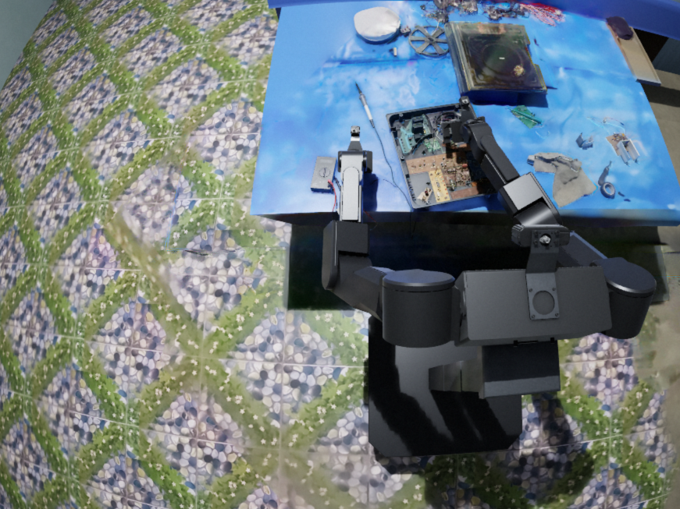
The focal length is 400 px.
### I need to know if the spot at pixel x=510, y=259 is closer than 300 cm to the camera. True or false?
True

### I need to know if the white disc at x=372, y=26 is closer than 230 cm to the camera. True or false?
True

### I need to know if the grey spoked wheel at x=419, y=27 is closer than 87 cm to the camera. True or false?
False

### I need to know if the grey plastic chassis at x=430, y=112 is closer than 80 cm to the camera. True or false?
False

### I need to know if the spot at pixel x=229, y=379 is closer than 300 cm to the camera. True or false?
True

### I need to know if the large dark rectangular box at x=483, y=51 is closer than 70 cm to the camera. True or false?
False

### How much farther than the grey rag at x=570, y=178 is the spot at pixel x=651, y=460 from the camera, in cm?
27 cm

